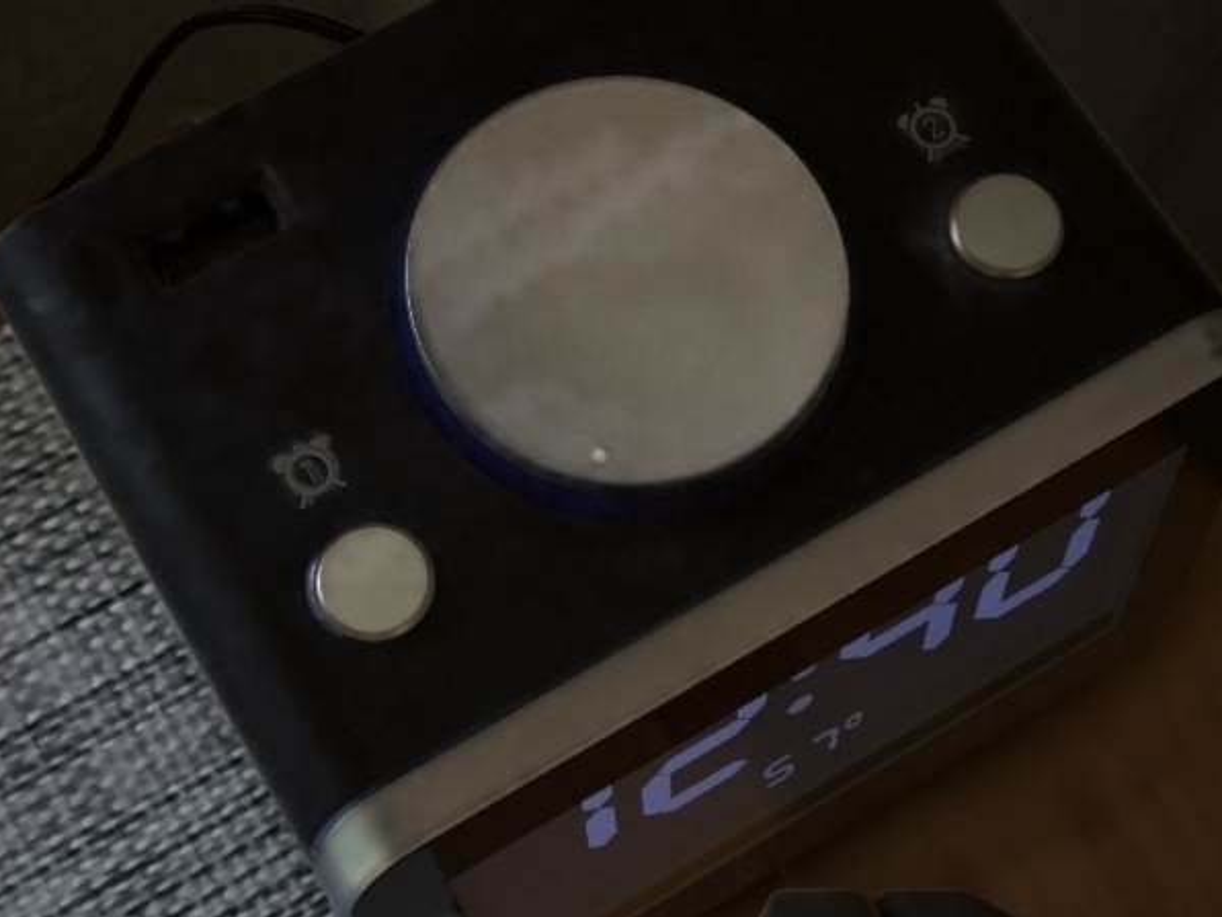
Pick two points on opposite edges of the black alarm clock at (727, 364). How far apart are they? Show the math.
Real span ≈ 9.4 cm
Edge pixels: (197, 660), (1114, 149)
Apparent span = √((1114 - 197)² + (660 - 149)²) = 1050 px
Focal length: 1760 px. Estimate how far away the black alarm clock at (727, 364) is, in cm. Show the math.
Distance from the camera = focal length · real span / apparent span = 1760 · 9.4 / 1050 = 15.8 cm
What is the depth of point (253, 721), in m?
0.150
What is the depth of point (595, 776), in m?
0.151
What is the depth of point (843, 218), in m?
0.158
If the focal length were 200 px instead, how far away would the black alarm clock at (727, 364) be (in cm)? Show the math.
Distance from the camera = focal length · real span / apparent span = 200 · 9.4 / 1050 = 1.8 cm
